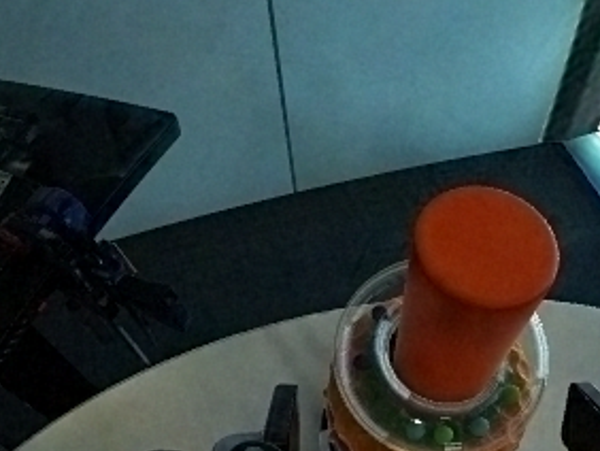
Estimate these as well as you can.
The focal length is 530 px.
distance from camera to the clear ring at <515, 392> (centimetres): 17
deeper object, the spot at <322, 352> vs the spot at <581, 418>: spot at <322, 352>
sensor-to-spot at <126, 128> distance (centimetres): 56
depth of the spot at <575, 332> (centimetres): 31
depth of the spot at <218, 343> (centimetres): 33
